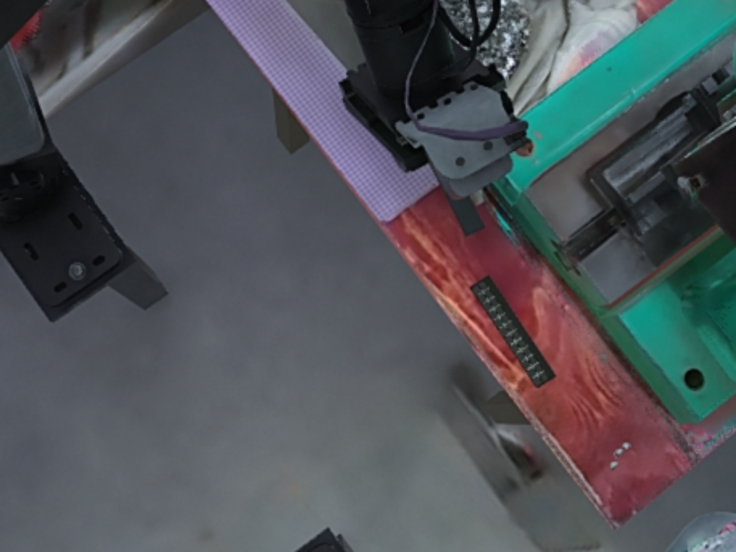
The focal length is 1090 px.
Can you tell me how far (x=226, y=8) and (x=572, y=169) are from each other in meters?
0.30

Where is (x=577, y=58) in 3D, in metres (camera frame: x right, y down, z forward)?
(0.163, -0.169, 0.856)

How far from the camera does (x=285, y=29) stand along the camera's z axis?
0.86m

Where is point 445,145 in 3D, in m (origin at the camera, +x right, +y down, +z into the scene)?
(0.047, -0.080, 0.668)

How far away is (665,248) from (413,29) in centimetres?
25.9

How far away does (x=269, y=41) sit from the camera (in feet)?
2.83

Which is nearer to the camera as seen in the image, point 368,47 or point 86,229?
point 368,47

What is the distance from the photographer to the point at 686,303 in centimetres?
80.0

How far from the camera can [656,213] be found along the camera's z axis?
2.600 ft

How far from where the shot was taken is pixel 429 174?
33.72 inches

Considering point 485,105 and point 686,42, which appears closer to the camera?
point 485,105

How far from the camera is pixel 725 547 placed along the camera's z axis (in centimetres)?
118.8

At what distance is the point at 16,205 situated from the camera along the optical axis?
0.75 metres

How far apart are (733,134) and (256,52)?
443 millimetres

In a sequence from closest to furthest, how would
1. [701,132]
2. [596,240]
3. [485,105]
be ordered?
[485,105] → [701,132] → [596,240]

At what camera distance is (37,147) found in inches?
27.07

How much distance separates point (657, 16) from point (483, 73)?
7.98 inches
